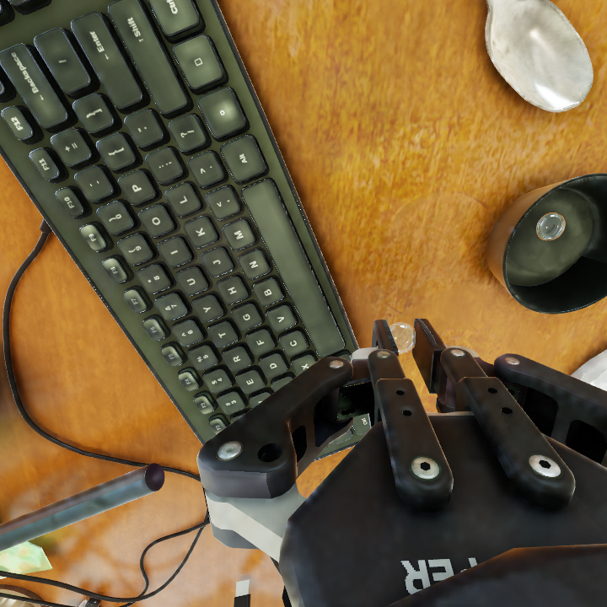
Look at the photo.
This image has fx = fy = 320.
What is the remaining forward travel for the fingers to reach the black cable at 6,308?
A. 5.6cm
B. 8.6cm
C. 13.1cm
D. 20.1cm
A
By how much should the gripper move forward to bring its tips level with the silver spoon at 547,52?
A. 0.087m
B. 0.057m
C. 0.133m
B
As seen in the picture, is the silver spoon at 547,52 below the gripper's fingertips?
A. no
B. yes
A
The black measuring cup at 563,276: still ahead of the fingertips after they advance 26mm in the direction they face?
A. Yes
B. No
A
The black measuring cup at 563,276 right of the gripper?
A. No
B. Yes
B
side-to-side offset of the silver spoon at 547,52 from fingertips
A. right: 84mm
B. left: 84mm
A
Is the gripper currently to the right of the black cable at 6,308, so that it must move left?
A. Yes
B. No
A
